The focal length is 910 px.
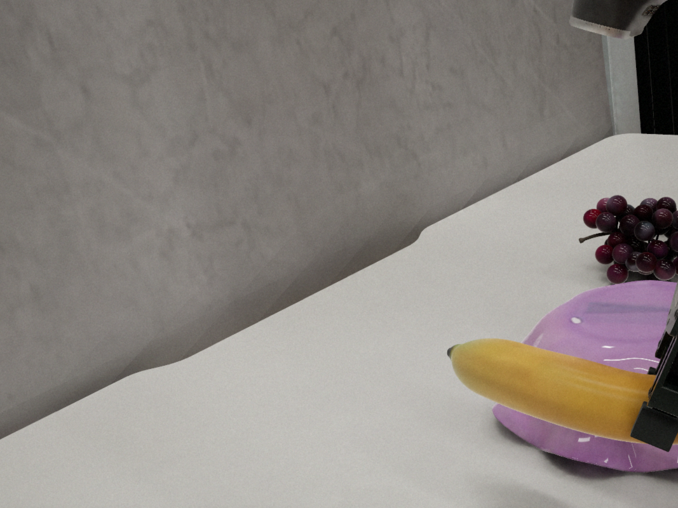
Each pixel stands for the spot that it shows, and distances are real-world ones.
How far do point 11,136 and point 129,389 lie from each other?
9.75 inches

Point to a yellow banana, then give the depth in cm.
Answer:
(613, 401), 45.7 cm

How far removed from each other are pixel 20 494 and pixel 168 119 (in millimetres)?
365

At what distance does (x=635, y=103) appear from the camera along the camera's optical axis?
1.33m

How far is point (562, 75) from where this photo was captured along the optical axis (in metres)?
1.23

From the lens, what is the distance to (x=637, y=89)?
1.33 meters

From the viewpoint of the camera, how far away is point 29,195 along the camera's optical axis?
0.79m

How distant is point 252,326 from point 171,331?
81 mm

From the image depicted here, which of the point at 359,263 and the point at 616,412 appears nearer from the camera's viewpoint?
the point at 616,412

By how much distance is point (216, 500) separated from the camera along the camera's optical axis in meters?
0.64

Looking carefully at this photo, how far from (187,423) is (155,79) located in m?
0.32

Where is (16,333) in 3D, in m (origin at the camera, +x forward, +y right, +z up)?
(0.794, -0.282, -0.070)

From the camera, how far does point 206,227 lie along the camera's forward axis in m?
0.91

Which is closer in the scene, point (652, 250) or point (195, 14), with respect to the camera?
point (652, 250)

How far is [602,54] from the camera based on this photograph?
1.28m

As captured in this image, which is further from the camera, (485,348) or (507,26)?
(507,26)

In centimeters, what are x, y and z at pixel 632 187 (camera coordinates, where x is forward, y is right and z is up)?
(108.1, 34.5, 7.8)

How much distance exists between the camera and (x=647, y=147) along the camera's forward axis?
1222 millimetres
